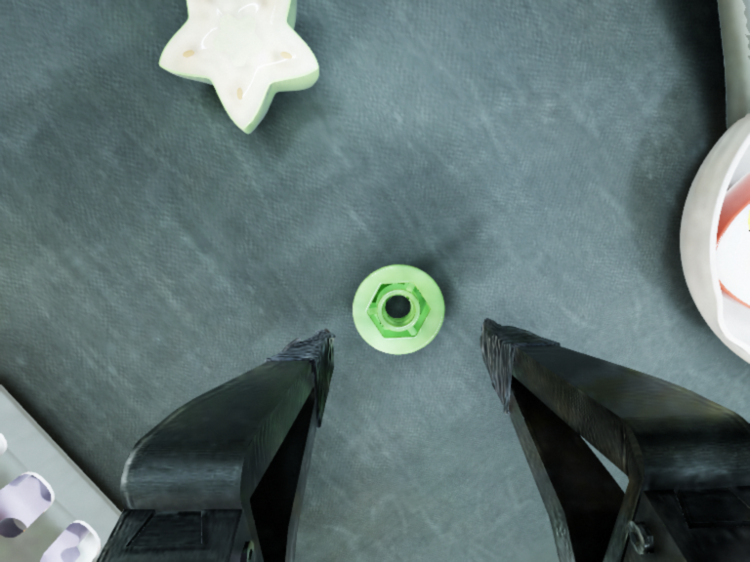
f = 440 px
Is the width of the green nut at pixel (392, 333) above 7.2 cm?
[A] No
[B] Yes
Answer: A
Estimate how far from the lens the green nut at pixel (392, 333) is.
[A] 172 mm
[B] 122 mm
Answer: A
